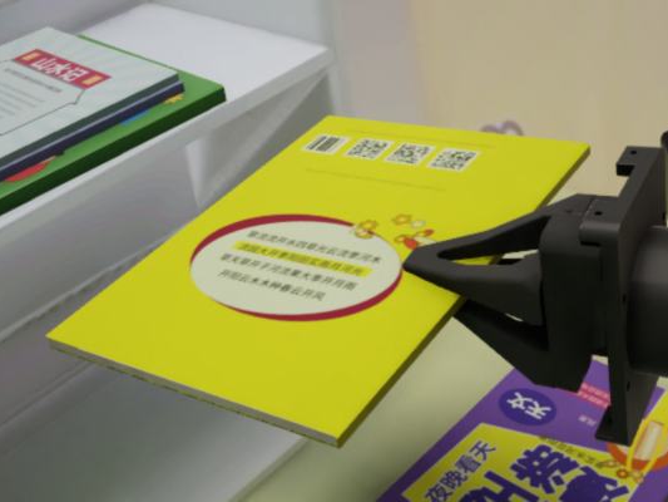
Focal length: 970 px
Question: depth of the yellow book located at (x=302, y=236)
Tell me briefly.
Answer: Somewhere near 46.2 cm.

Question: I'd like the distance from the camera to point (x=649, y=222). Answer in a sentence.
Answer: Point (x=649, y=222) sits about 36.7 cm away.

Question: please estimate depth for point (x=468, y=192)
Tell me briefly.
Answer: Approximately 46.6 cm.

Question: distance from point (x=648, y=313) to the yellow book located at (x=302, y=236)? Answer in a sentence.
Answer: My estimate is 17.2 cm.

Question: what depth is point (x=156, y=501) at
Answer in a sentence.
Answer: The camera is 67.9 cm from point (x=156, y=501).

